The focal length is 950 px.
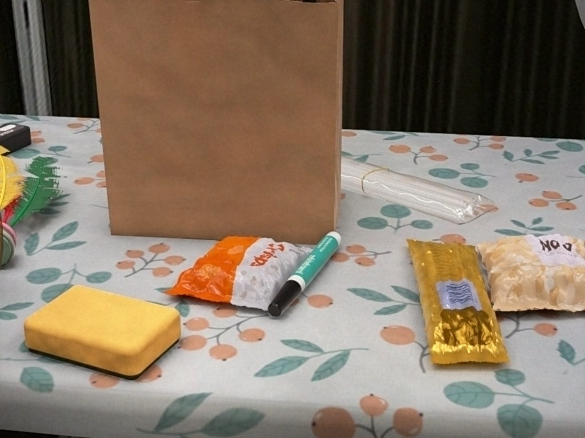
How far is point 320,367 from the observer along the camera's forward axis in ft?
2.259

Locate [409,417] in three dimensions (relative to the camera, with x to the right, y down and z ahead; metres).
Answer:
(0.078, 0.133, 0.638)

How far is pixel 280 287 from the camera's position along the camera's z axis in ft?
2.562

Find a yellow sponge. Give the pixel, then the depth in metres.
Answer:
(116, 345), 0.663 metres

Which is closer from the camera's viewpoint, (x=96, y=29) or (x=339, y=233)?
(x=96, y=29)

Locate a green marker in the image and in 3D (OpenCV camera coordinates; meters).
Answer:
[310,272], at (0.015, 0.045, 0.800)

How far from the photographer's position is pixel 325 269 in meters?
0.835

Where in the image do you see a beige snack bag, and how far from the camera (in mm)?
(545, 278), 767 mm

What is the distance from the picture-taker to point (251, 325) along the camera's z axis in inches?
29.27

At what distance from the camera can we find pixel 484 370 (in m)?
0.687

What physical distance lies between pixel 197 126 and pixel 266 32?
106mm

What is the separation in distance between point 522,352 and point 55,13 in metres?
0.888

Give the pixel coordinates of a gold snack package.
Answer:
[479, 336]

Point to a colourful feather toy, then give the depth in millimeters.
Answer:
(36,191), 921 millimeters

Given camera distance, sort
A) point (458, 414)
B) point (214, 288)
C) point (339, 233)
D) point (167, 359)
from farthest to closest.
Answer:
point (339, 233), point (214, 288), point (167, 359), point (458, 414)

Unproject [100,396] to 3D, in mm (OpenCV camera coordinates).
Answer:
(-133, 123, 656)

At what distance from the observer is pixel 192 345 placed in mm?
715

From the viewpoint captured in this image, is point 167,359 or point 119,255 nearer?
point 167,359

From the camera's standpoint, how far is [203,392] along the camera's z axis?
0.657 metres

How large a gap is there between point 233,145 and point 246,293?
0.511ft

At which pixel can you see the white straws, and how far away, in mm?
(384, 182), 973 mm

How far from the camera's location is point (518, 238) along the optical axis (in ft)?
2.712

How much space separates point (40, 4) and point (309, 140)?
2.075 ft
